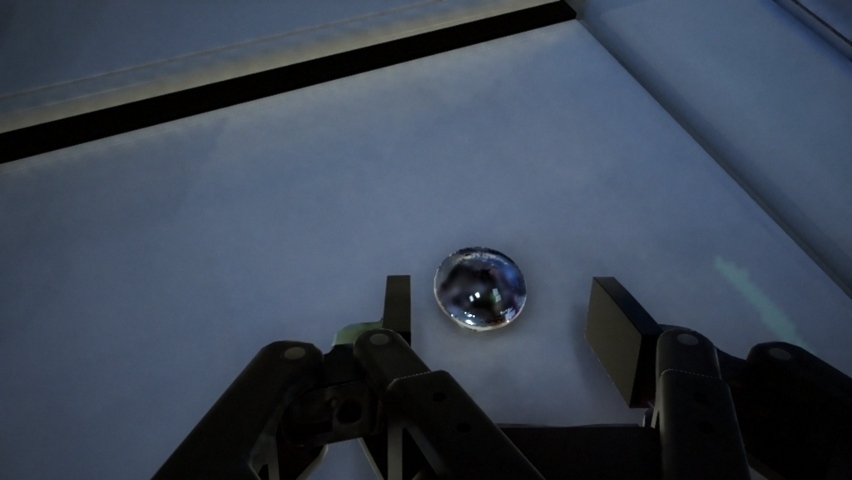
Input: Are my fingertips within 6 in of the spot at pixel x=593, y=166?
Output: yes
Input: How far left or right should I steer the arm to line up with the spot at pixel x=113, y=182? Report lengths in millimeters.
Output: left: 150
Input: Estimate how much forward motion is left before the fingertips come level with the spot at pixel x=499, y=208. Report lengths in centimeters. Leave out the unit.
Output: 6.1
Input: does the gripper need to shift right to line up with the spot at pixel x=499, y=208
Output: yes
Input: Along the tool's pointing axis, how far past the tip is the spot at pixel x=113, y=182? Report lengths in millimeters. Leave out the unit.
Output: 70
